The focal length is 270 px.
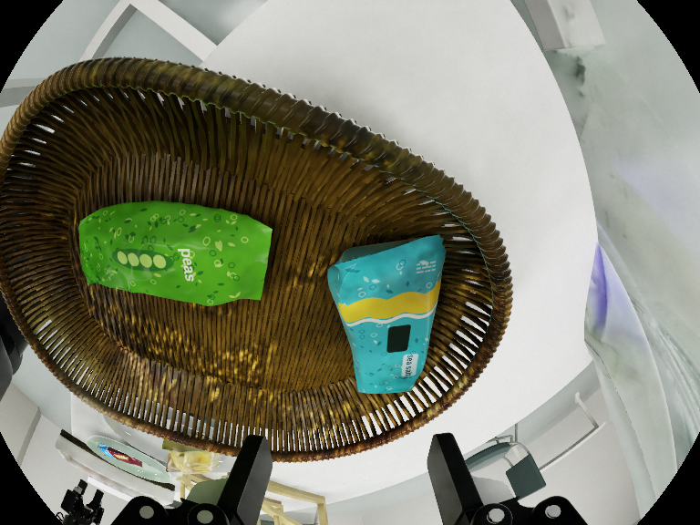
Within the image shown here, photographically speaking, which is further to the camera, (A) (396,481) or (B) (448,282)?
(A) (396,481)

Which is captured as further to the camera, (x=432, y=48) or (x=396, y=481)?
(x=396, y=481)

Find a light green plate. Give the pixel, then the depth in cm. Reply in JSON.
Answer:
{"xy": [153, 471], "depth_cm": 31.5}

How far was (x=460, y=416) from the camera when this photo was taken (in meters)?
0.287

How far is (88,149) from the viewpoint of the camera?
81 mm

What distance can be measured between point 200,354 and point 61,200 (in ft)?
0.461

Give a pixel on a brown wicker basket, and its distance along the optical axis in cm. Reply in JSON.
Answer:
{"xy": [231, 169], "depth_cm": 10.8}

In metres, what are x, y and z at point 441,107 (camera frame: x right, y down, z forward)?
(0.046, -0.078, 0.113)

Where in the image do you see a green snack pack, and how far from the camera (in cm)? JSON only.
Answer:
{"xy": [162, 233], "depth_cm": 10.2}

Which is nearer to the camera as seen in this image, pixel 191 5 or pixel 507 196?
pixel 507 196

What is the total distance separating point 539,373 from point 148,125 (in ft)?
1.459

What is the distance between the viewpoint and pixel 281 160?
9.9cm

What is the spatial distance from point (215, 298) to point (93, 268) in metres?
0.081

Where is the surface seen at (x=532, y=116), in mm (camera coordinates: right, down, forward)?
(110, -88, 118)

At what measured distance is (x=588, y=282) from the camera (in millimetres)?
204

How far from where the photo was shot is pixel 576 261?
0.184 m

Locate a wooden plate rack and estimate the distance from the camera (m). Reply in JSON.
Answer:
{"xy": [290, 490], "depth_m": 0.356}

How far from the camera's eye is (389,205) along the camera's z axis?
0.374ft

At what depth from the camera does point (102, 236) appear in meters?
0.094

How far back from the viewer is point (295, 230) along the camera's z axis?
130mm

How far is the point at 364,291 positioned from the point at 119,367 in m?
0.205
